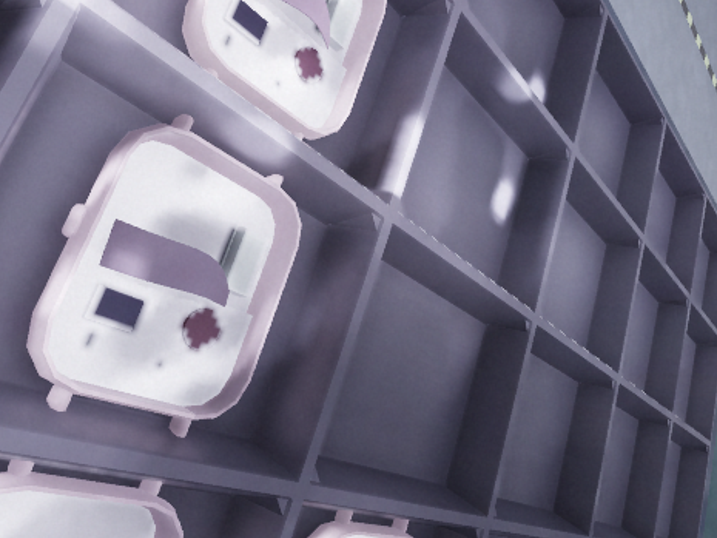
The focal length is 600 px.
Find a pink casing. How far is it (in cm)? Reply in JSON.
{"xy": [202, 248], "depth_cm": 11.1}
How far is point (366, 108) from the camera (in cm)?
14.4
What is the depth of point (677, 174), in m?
0.300
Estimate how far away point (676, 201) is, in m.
0.318
